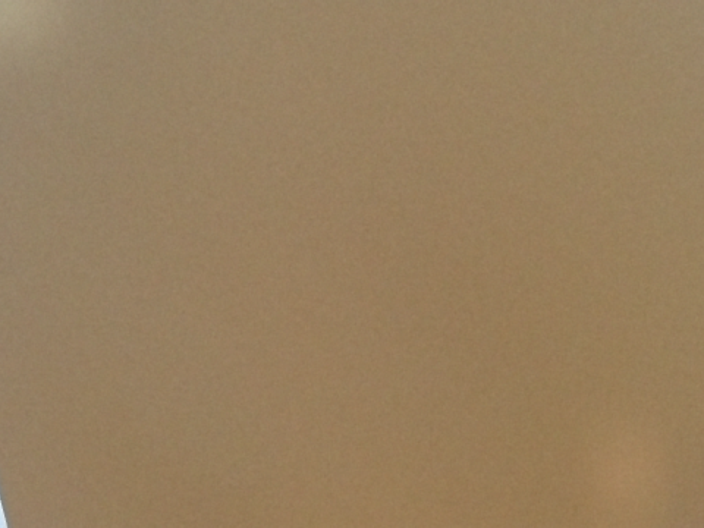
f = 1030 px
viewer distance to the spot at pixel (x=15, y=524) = 0.564m
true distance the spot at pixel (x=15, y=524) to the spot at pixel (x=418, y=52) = 0.394m
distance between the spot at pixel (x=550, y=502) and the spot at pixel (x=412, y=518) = 0.064m
